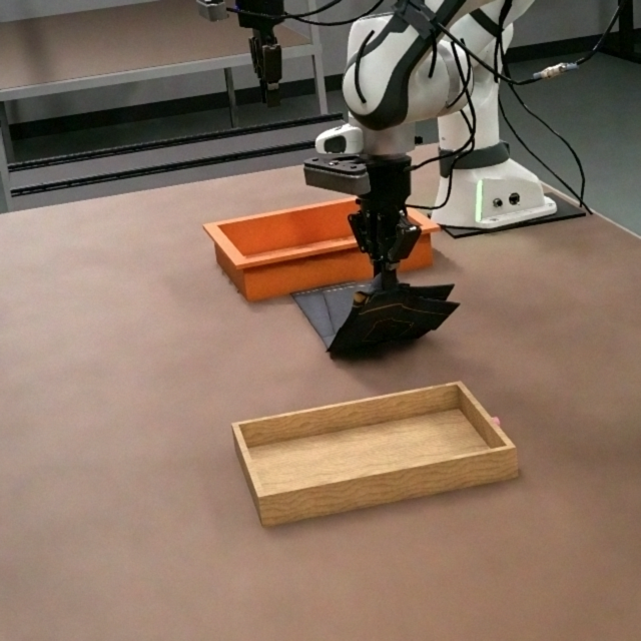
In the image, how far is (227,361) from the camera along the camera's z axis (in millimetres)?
2048

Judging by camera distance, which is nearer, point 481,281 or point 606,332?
point 606,332

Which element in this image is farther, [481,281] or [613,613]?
[481,281]

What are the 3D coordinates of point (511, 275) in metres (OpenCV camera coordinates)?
(0.317, -0.074, 2.272)

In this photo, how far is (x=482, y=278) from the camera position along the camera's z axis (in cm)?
227.4

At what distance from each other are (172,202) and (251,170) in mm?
498

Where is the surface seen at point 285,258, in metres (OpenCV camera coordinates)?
(-0.058, -0.103, 2.274)

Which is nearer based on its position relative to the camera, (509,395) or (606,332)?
(509,395)

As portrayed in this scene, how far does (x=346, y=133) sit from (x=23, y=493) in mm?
617

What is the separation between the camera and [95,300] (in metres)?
2.392

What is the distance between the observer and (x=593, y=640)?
1270mm

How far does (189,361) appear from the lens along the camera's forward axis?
206.6 cm

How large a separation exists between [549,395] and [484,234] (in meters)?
0.748

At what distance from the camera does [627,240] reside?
237.9 centimetres

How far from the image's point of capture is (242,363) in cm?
203.4

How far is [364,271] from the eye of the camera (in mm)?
2335

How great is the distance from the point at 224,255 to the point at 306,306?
269 millimetres
